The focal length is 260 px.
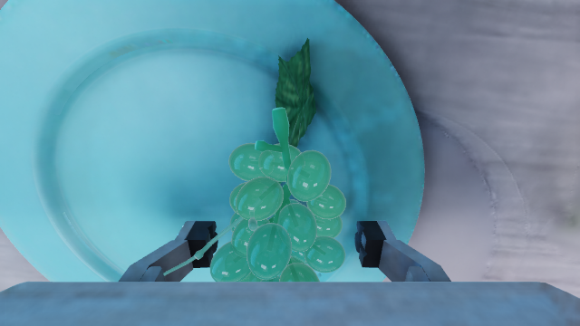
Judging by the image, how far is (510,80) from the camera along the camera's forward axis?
0.132 meters

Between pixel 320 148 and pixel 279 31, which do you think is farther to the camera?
pixel 320 148

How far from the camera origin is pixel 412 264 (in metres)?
0.108

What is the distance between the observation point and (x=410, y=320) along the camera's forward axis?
75mm

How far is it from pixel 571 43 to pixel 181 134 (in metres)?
0.199

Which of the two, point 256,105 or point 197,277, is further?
point 197,277

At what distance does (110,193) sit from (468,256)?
0.779 feet

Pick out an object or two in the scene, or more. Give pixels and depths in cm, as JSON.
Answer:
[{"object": "green grapes", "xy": [266, 238], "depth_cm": 8.9}]

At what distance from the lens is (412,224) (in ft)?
0.494

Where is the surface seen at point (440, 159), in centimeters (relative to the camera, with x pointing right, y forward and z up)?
(8.8, 15.0, 0.2)

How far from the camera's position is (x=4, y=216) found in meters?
0.148

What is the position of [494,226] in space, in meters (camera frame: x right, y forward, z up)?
(0.135, 0.170, -0.042)

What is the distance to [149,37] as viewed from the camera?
114 millimetres

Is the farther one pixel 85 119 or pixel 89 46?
pixel 85 119

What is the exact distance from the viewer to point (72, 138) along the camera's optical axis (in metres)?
0.137

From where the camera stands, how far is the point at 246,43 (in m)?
0.113

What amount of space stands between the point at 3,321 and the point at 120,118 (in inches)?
3.57

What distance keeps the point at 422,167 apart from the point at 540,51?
0.079 meters
